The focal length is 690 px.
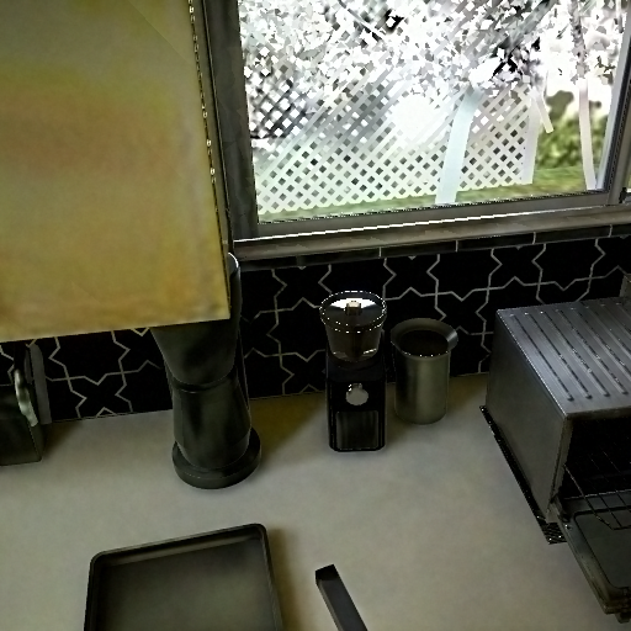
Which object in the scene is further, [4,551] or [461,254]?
[461,254]

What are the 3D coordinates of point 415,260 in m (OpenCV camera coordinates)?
(0.195, -0.106, 1.345)

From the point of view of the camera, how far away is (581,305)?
4.148 feet

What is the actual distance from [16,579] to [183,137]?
2.567 ft

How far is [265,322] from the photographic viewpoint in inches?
54.21

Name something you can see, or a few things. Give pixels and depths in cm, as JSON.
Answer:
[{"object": "metal container", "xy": [422, 386], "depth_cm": 133.2}, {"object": "coffee grinder", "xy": [359, 358], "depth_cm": 126.2}]

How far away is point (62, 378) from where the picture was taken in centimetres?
138.8

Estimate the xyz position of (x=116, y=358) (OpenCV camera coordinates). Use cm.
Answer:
(-39.6, 8.5, 137.8)

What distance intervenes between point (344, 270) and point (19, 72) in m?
0.723

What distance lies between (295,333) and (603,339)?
575 millimetres

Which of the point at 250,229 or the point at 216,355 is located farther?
the point at 250,229

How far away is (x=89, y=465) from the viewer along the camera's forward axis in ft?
4.375

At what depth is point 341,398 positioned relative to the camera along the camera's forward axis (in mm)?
1255

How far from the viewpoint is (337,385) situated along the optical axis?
4.073 ft

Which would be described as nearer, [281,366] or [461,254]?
[461,254]

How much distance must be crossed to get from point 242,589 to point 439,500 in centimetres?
37.4

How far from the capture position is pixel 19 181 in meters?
0.804

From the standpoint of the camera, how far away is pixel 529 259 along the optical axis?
1375 mm
